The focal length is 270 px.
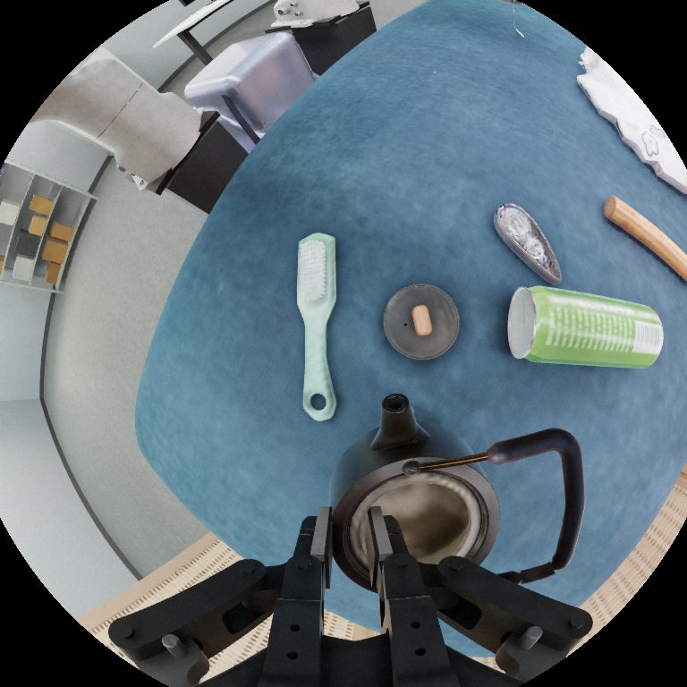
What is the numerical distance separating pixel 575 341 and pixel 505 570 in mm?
241

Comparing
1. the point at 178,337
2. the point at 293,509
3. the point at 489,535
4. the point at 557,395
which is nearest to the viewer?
the point at 489,535

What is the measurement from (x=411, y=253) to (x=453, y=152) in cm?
12.6

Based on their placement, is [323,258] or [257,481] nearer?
[323,258]

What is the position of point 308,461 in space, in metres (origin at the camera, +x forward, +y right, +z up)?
(0.224, -0.032, -0.107)

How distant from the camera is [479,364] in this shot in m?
0.191

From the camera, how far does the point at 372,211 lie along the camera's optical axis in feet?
0.717

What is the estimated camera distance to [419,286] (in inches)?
7.62

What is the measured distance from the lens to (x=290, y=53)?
0.965ft

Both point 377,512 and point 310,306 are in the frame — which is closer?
point 377,512

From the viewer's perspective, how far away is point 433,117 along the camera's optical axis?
205 mm

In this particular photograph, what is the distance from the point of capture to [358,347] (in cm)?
21.7

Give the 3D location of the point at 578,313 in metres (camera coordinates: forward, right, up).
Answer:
(0.124, 0.153, 0.020)

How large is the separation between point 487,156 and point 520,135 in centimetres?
6.5

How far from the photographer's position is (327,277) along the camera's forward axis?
0.222 m

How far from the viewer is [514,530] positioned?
170 mm

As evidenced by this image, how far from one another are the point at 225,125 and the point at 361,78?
1.137 feet
